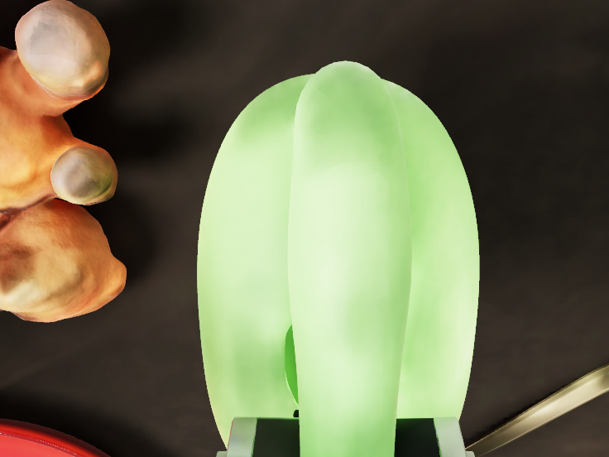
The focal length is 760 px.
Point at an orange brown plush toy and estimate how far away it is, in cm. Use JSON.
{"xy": [10, 118], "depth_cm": 26.1}
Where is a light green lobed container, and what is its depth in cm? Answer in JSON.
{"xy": [330, 214], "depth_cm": 11.7}
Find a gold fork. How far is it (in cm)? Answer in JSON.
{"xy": [534, 416], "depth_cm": 35.9}
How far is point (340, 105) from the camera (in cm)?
12.4
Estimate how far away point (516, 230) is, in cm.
32.4
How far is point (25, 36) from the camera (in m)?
0.232
